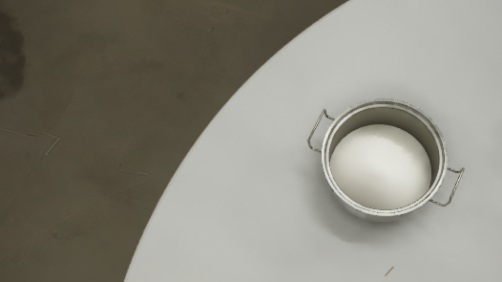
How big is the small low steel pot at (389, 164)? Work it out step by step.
Real size ≈ 9.9 cm
Edge pixels: (324, 174), (444, 141)
Size in the image = √((444 - 324)² + (174 - 141)²) = 124 px
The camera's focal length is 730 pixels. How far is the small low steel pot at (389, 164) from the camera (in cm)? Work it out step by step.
Depth = focal length × real size / size in the image = 730 × 9.9 / 124 = 58.3 cm
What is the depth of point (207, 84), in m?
1.46
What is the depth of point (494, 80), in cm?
63.2
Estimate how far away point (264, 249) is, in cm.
59.9
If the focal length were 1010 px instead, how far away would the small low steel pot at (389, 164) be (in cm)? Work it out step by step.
Depth = focal length × real size / size in the image = 1010 × 9.9 / 124 = 80.6 cm
